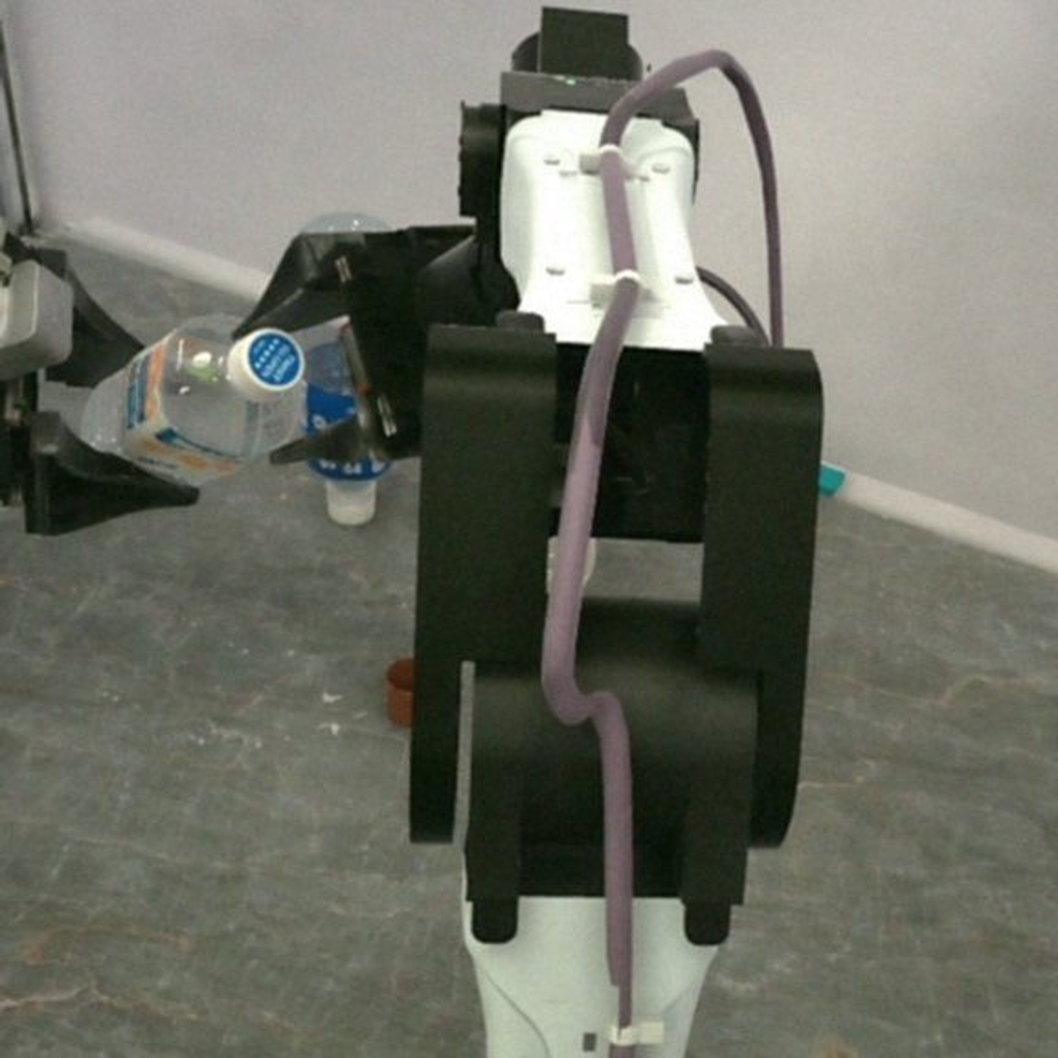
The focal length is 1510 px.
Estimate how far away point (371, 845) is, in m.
0.801
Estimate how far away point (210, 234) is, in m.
1.270
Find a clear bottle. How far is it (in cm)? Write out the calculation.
Location: (147, 423)
Endpoints: (149, 347), (234, 471)
Apparent size = sqrt((234 - 149)**2 + (471 - 347)**2) = 150 px
Real size ~ 7.4 cm
Depth = focal length * real size / apparent size = 1510 * 7.4 / 150 = 74.5 cm
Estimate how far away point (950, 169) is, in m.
0.985
